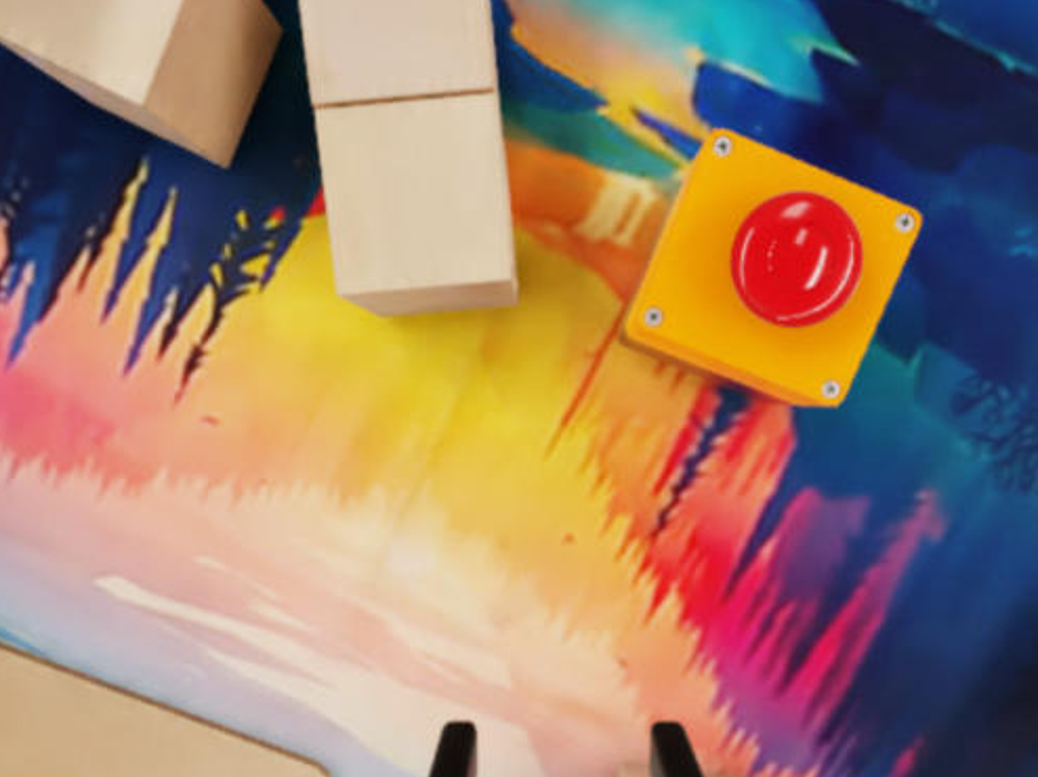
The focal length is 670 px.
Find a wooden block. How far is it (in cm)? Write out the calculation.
Pixel: (396, 259)
Opposite edges: (407, 101), (426, 312)
Size in pixels = √((426 − 407)² + (312 − 101)²) = 212 px
Real size ≈ 7.1 cm
Depth = focal length × real size / size in pixels = 670 × 7.1 / 212 = 22.4 cm
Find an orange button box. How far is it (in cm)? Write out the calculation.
Pixel: (753, 318)
Opposite edges: (657, 230), (877, 323)
Size in pixels = √((877 − 657)² + (323 − 230)²) = 239 px
Real size ≈ 7.9 cm
Depth = focal length × real size / size in pixels = 670 × 7.9 / 239 = 22.1 cm
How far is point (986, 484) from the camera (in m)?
0.28
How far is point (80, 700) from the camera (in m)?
0.29
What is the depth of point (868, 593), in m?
0.29
